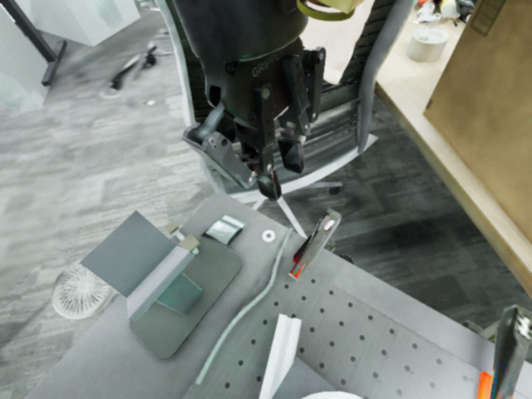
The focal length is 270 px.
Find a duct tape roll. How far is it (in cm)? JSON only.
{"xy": [428, 38], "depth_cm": 70.1}
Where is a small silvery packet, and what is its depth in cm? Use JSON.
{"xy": [219, 233], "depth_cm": 40.3}
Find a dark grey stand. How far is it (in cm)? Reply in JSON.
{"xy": [165, 274], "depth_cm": 21.3}
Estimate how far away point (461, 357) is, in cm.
29.8
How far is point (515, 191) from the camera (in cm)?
40.9
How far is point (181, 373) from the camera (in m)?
0.32
